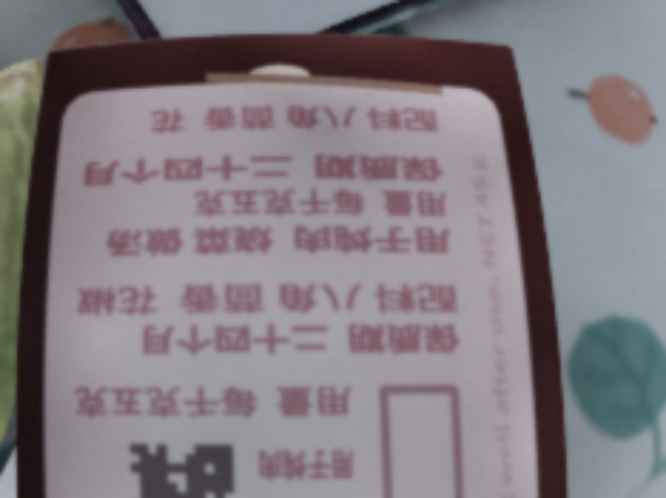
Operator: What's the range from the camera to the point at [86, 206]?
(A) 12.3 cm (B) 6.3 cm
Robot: B
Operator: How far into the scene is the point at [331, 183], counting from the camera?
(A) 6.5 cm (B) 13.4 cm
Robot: A
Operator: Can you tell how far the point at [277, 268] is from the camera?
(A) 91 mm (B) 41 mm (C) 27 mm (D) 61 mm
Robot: D
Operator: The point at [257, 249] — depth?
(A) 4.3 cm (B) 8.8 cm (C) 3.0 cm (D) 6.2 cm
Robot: D
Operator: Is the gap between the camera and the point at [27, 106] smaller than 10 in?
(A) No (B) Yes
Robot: B
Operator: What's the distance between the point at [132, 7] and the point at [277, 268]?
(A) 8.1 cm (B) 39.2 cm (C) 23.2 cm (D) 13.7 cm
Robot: D
